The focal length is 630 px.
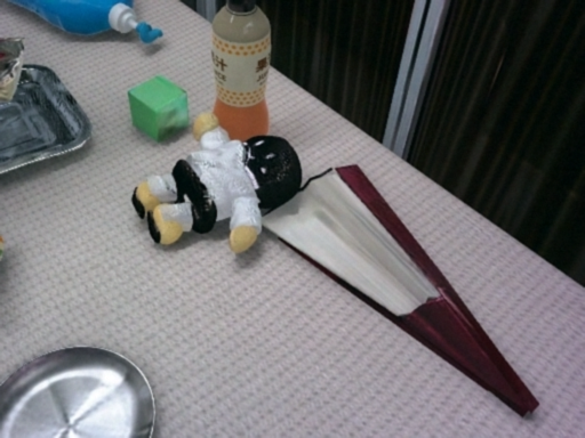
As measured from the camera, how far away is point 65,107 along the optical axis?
76.1cm

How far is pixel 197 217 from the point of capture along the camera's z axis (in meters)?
0.64

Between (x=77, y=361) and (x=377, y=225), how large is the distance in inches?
12.99

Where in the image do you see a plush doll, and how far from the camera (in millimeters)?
[221,191], 634 millimeters

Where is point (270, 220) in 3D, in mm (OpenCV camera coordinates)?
(-24, 2, 670)

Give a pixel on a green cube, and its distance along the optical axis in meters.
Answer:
(165, 118), 0.734 meters

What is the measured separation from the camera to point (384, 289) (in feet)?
2.05

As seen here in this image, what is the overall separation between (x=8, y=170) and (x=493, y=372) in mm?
537

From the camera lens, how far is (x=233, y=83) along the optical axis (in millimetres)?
670

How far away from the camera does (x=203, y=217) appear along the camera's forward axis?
0.64 metres

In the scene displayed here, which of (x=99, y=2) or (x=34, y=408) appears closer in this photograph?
(x=34, y=408)

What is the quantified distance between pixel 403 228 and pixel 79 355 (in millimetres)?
344

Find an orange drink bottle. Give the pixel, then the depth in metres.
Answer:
(241,34), 0.629 metres

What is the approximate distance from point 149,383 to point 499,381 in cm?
30.8

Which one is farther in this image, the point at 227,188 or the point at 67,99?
the point at 67,99

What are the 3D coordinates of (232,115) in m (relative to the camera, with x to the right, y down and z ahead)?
(-0.067, -0.116, 0.705)

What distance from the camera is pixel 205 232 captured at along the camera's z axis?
652mm

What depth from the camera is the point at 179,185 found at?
640 millimetres

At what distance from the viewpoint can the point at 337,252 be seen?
0.65 m
